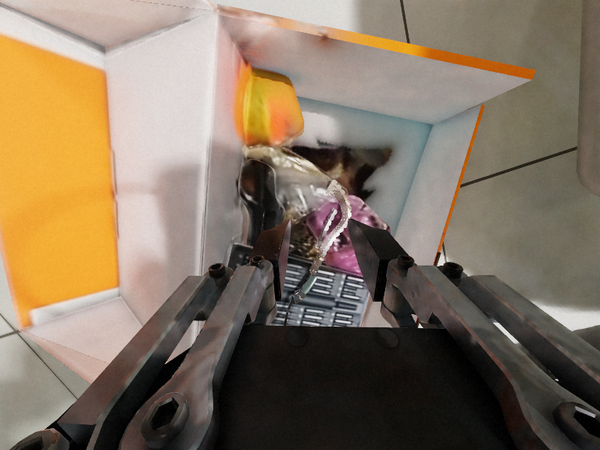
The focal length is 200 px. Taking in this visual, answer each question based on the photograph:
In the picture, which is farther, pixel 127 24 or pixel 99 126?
pixel 99 126

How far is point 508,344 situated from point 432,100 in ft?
0.56

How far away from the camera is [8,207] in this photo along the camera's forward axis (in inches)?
6.95

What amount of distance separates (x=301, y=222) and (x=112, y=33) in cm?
21.1

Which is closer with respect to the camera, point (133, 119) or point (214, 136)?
point (214, 136)

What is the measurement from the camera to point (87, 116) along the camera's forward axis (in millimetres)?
193

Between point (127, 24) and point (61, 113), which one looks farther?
point (61, 113)

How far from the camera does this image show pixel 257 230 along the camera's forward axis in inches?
7.26

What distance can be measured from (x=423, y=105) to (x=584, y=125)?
0.600ft

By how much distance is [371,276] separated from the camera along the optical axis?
8.5 centimetres

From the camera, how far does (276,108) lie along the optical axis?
0.16m

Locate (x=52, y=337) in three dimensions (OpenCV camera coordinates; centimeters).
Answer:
(-24.9, 11.3, 20.3)

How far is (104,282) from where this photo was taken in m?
0.25

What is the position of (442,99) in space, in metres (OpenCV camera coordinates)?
(0.101, -0.089, 0.143)

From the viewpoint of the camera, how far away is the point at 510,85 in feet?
0.36

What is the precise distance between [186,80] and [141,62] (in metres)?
0.07

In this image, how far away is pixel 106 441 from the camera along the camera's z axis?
1.06 inches
